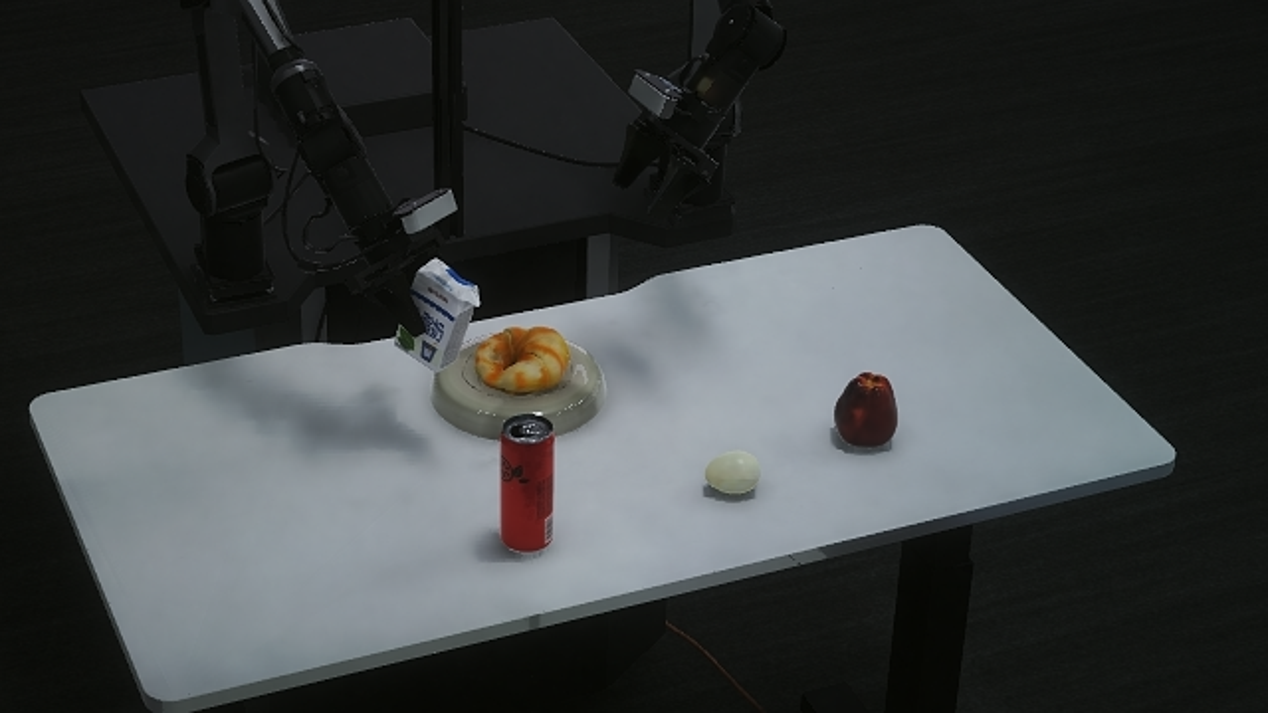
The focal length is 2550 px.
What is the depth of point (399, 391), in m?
2.999
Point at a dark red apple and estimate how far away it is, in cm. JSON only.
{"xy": [864, 408], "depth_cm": 288.6}
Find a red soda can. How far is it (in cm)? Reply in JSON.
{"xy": [522, 466], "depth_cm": 266.8}
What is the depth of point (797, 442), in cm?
293.1
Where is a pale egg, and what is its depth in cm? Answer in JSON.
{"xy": [738, 468], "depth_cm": 281.1}
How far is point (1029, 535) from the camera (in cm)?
406.5
